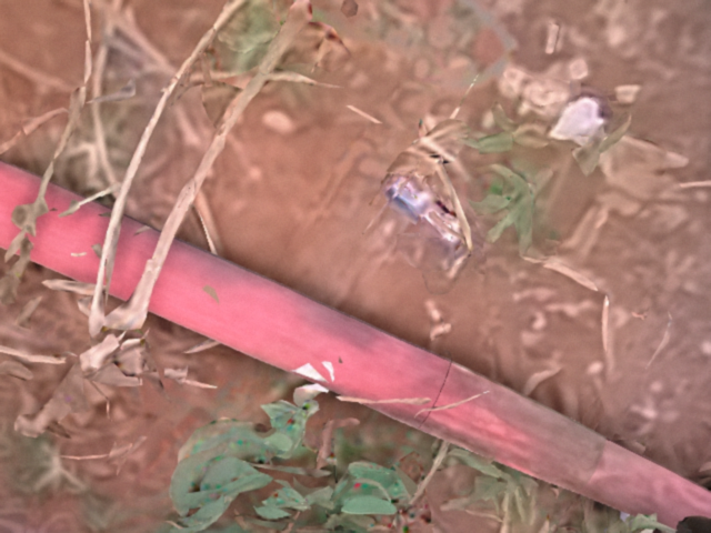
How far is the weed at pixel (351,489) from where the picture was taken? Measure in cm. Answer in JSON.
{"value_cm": 39.9}

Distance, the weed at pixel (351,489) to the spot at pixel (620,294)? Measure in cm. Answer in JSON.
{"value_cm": 18.1}

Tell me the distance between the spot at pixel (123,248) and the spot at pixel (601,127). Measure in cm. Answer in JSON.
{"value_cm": 25.1}

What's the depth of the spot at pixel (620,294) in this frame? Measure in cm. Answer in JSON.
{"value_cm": 43.5}

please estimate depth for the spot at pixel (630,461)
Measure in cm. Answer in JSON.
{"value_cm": 42.5}

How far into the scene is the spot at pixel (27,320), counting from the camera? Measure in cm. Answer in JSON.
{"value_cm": 40.0}

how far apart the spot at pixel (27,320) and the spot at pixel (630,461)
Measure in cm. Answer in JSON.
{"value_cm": 32.5}

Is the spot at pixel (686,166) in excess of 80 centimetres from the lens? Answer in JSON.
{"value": false}

